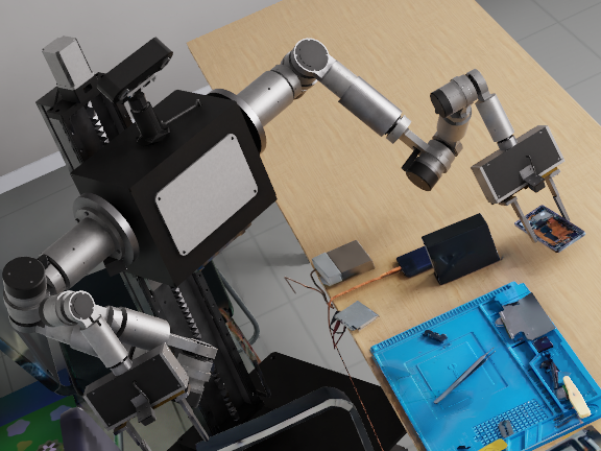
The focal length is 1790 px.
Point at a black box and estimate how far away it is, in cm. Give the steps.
Location: (467, 253)
Edges: (431, 260), (491, 236)
Span in the image = sqrt((491 - 431)^2 + (260 - 236)^2) = 65 px
True span: about 12.3 cm
Distance from the camera = focal length * true span / span in the image = 1790 * 12.3 / 65 = 338.7 cm
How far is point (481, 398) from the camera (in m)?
3.107
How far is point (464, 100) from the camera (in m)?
3.293
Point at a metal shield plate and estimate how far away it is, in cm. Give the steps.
Location: (535, 316)
Edges: (505, 329), (543, 309)
Span in the image = sqrt((543 - 505)^2 + (329 - 309)^2) = 43 px
True span: about 7.9 cm
Distance from the camera = focal length * true span / span in the image = 1790 * 7.9 / 43 = 328.9 cm
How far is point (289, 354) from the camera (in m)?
4.698
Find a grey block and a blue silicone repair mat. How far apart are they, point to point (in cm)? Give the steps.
Grey block: pixel (341, 262), depth: about 355.2 cm
Blue silicone repair mat: pixel (405, 363), depth: about 325.4 cm
Gap across the image: about 21.7 cm
Depth gap = 355.2 - 325.4 = 29.8 cm
Straight-line distance = sqrt(gap across the image^2 + depth gap^2) = sqrt(21.7^2 + 29.8^2) = 36.9 cm
